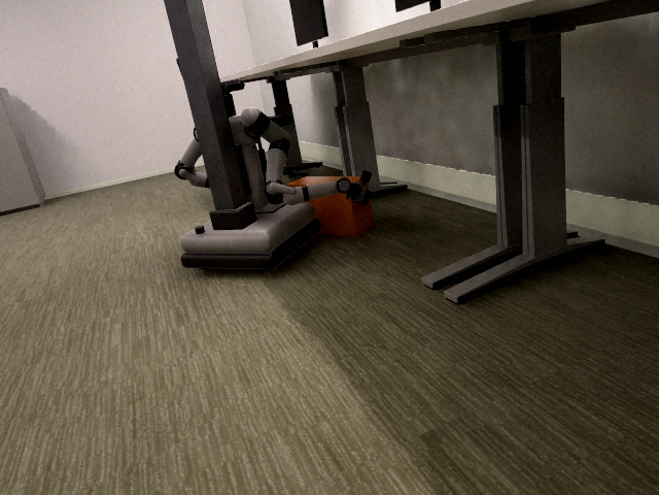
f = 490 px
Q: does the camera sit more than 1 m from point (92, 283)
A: yes
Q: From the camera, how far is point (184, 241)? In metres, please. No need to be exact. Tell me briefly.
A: Roughly 2.1 m from the viewpoint.
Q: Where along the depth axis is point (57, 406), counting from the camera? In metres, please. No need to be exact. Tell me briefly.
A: Around 1.4 m.
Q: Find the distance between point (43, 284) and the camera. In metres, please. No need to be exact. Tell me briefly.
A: Looks like 2.4 m.
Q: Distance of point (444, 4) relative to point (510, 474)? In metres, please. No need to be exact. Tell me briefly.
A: 2.1 m
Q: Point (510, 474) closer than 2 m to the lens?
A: yes
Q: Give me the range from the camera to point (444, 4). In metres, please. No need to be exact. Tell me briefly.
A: Looks like 2.3 m.
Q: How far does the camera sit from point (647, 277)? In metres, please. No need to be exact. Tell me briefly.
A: About 1.5 m.
